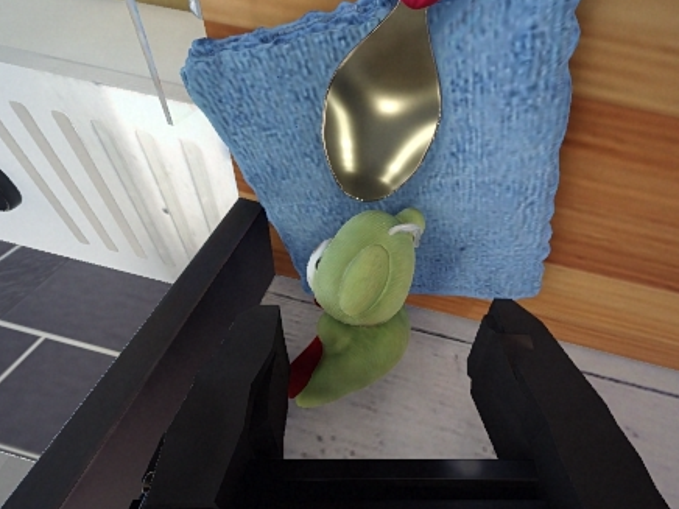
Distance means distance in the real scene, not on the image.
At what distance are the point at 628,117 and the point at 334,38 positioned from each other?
8.1 cm

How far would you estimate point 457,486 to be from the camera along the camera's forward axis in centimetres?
6.1

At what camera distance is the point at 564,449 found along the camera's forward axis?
5.3 cm

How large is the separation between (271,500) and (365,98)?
0.312ft

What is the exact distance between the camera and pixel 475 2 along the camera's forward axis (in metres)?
0.07

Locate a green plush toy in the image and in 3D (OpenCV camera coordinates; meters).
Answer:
(357, 279), at (0.005, 0.006, 0.079)

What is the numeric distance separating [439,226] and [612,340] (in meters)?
0.11

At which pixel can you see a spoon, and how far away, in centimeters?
[377, 156], 9.7 centimeters

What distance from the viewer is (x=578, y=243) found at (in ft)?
0.36

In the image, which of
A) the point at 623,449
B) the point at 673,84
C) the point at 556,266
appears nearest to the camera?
the point at 623,449

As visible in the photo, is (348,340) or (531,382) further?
(348,340)

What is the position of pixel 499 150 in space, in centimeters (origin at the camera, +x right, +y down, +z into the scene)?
(4.6, -2.9, 8.7)

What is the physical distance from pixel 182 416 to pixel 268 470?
2.0cm

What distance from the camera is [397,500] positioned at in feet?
0.19

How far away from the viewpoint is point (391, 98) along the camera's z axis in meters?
0.09

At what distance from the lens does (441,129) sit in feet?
0.29

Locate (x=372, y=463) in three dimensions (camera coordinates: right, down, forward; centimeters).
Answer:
(0.7, 4.2, 6.3)

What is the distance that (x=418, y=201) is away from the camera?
10.8 centimetres

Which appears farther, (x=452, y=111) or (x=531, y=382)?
(x=452, y=111)
